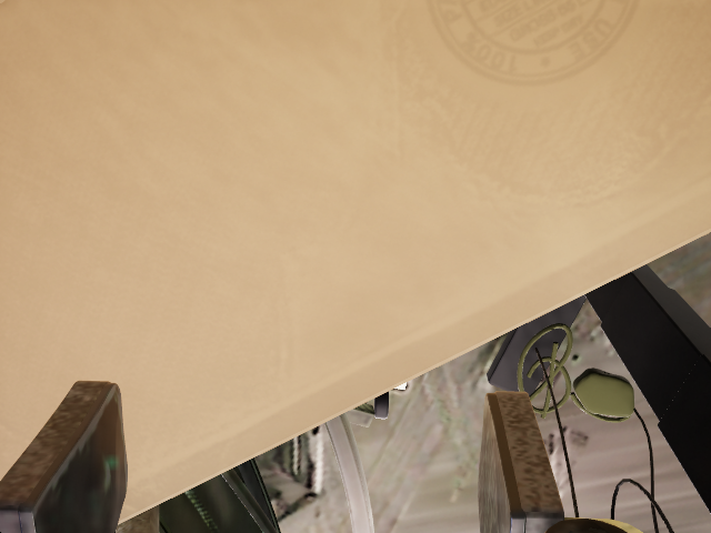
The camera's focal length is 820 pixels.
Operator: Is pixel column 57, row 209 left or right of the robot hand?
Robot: From what I can see, left.
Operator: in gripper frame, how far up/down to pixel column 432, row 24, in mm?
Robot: You'd move 61 millimetres up.
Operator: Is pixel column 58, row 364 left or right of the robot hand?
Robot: From what I can see, left.
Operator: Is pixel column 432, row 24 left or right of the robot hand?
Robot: From what I can see, right.
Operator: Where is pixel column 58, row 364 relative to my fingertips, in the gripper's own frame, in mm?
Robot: Move 76 millimetres left, 34 millimetres down and 84 millimetres forward.
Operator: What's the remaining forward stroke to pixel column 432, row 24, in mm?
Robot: Around 81 millimetres to go.
